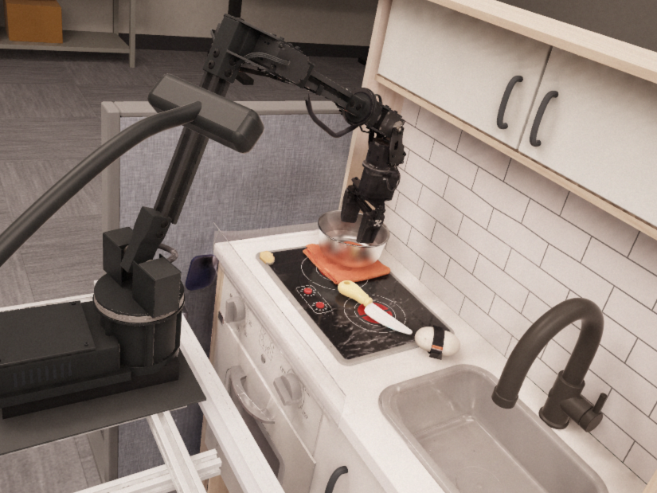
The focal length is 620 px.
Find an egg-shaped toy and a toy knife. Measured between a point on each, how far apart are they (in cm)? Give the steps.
Egg-shaped toy: at (434, 346), depth ≈ 82.2 cm
Toy knife: at (383, 316), depth ≈ 88.1 cm
Offset in the image plane ≈ 7.1 cm
Depth offset = 88.1 − 82.2 = 5.9 cm
Distance = √(offset in the image plane² + depth offset²) = √(7.1² + 5.9²) = 9.2 cm
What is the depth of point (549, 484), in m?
0.742
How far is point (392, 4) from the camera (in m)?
0.883
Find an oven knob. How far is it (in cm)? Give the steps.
Position in the image: (293, 387)
Edge pixels: (282, 375), (296, 403)
Size in pixels = √((296 − 282)² + (403 − 375)²) = 31 px
Actual size ≈ 4.1 cm
Depth = focal length × actual size / size in pixels = 620 × 4.1 / 31 = 82.0 cm
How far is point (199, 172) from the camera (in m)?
1.007
